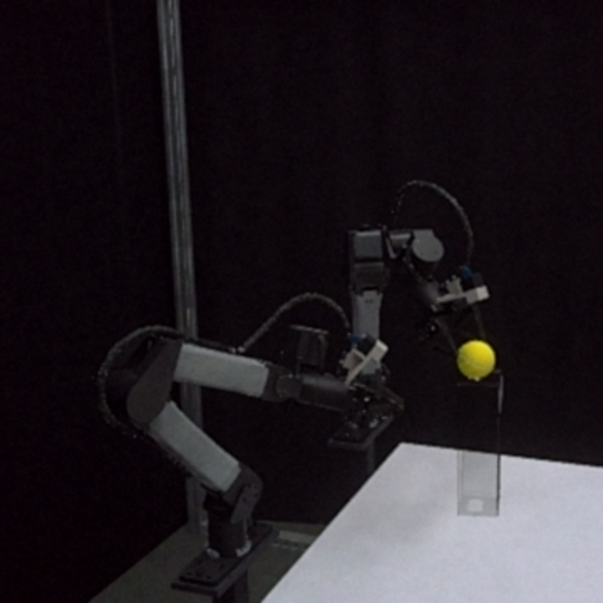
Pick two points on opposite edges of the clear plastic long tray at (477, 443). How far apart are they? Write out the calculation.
Actual size ~ 7.7 cm
Edges: (457, 443), (500, 443)
Size in pixels = 500 - 457 = 43 px
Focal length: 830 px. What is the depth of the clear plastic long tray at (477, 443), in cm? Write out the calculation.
Distance = focal length * actual size / size in pixels = 830 * 7.7 / 43 = 148.6 cm
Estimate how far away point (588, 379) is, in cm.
262.5
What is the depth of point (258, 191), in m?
2.703
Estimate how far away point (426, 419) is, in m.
2.782
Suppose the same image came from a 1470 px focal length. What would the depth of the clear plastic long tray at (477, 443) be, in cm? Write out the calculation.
Distance = focal length * actual size / size in pixels = 1470 * 7.7 / 43 = 263.2 cm
